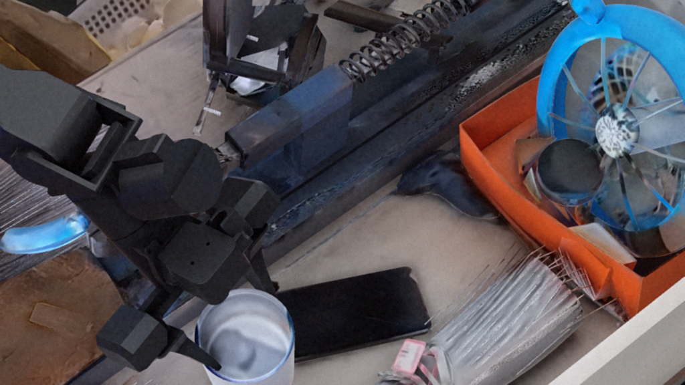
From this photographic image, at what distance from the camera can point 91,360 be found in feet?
4.691

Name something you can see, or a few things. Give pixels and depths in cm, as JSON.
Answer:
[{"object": "black phone", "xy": [389, 293], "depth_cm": 154.0}, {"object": "dark grey cylinder", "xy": [564, 179], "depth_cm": 151.8}]

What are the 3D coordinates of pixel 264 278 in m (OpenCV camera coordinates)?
(-0.066, 0.073, 1.345)

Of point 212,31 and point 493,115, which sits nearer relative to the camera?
point 212,31

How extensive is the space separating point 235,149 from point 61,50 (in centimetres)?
47.4

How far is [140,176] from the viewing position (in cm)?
119.3

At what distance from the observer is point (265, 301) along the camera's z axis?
1.358 metres

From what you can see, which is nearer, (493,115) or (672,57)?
(672,57)

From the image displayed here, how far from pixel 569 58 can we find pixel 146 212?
549 millimetres

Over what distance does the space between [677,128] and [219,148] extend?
0.439m

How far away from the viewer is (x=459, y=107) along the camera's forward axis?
1.625 metres

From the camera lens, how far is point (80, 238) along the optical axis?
1528 millimetres

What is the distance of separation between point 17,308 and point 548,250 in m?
0.518

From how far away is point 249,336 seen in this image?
1.346 meters

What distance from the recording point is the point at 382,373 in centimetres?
143.7

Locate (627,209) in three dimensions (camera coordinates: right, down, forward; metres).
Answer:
(0.270, 0.016, 1.503)

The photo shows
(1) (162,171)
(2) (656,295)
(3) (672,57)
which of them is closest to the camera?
(1) (162,171)

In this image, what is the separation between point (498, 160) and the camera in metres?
1.634
